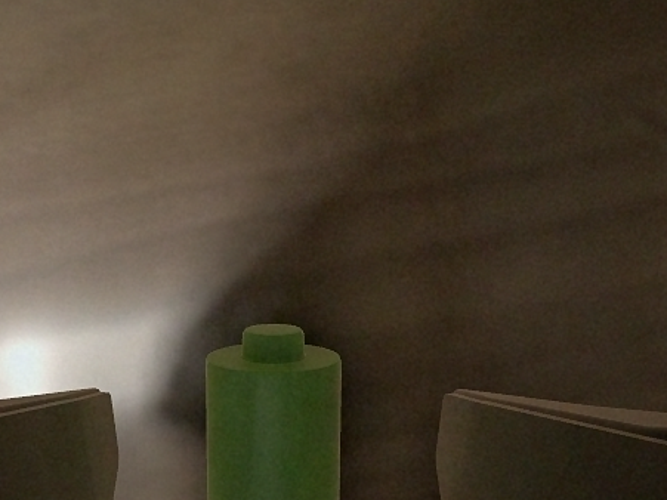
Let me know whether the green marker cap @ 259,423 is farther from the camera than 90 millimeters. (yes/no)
yes
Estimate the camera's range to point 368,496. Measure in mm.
141 millimeters from the camera.
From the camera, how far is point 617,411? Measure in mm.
It's about 80 millimeters away.
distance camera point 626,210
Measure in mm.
About 138 millimeters from the camera.
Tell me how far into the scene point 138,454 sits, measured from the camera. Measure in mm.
Approximately 139 millimeters.
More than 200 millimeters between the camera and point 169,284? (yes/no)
no
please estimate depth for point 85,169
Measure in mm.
It's about 134 millimeters away.
